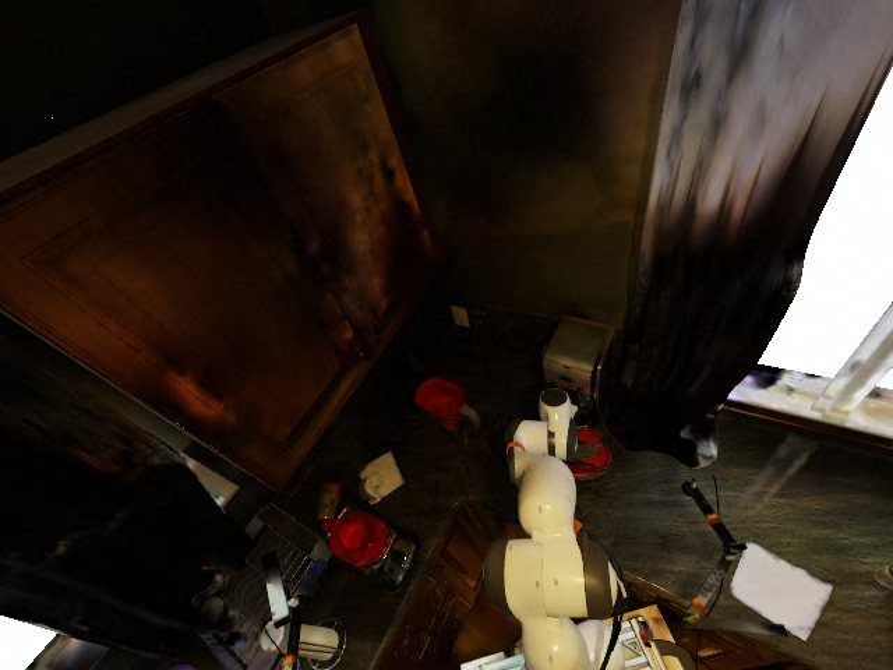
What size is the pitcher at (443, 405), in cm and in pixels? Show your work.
Physical size ≈ 28.4 cm
Edges: (428, 378), (465, 442)
Size in the image = √((465 − 428)² + (442 − 378)²) = 74 px
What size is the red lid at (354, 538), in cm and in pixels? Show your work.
Physical size ≈ 18.0 cm
Edges: (330, 548), (386, 527)
Size in the image = √((386 − 330)² + (548 − 527)²) = 60 px
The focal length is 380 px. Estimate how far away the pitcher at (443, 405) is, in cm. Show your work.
Depth = focal length × physical size / size in the image = 380 × 28.4 / 74 = 145.8 cm
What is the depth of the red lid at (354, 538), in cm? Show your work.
Depth = focal length × physical size / size in the image = 380 × 18.0 / 60 = 114.0 cm
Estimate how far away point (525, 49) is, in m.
0.84
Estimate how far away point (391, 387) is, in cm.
177.5
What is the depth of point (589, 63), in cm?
80.1
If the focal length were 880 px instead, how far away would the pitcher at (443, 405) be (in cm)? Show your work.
Depth = focal length × physical size / size in the image = 880 × 28.4 / 74 = 337.7 cm
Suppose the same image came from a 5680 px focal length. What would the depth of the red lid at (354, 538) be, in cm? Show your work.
Depth = focal length × physical size / size in the image = 5680 × 18.0 / 60 = 1704.0 cm
